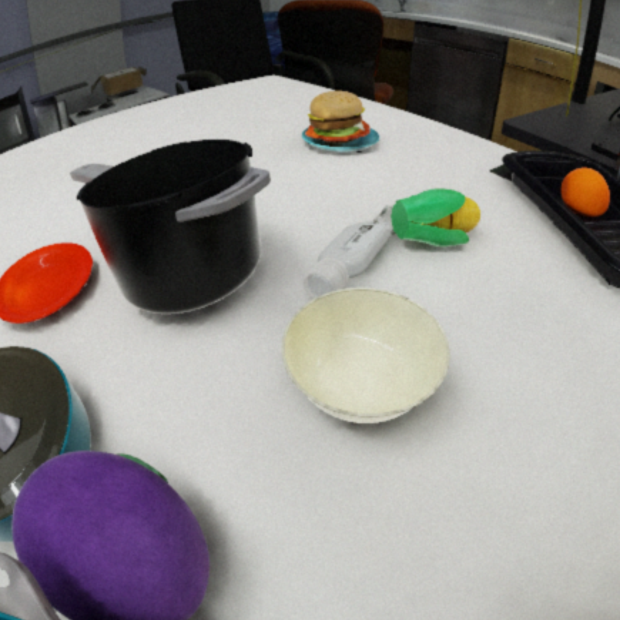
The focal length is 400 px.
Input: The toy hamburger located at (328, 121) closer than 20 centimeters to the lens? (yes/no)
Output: No.
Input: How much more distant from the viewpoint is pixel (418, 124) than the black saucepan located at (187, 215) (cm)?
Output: That's about 34.1 centimeters.
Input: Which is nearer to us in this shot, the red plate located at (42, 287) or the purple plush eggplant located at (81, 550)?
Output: The purple plush eggplant, by the look of it.
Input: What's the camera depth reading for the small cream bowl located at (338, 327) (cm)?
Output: Its depth is about 23.1 centimeters.
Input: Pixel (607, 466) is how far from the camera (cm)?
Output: The depth is 16.6 centimeters.
